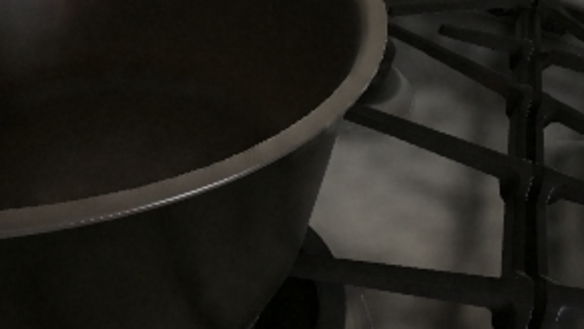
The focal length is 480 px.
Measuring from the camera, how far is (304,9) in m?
0.19

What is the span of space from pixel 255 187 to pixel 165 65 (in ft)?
0.53

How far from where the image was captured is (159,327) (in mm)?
129

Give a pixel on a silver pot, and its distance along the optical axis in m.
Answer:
(17, 161), 0.215 m

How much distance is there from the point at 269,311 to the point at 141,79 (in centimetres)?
13.2

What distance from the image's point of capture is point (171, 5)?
0.738 ft

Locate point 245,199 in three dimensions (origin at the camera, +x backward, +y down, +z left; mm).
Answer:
(-107, 7, 9)

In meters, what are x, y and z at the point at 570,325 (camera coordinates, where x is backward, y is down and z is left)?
(-0.260, 0.090, -0.158)

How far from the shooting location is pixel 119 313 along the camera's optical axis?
0.12m

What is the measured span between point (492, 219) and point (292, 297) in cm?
15.6

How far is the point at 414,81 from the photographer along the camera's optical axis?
426mm

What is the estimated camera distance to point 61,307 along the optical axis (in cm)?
10.7

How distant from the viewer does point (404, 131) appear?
26.1 centimetres

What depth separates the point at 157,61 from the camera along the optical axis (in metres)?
0.25
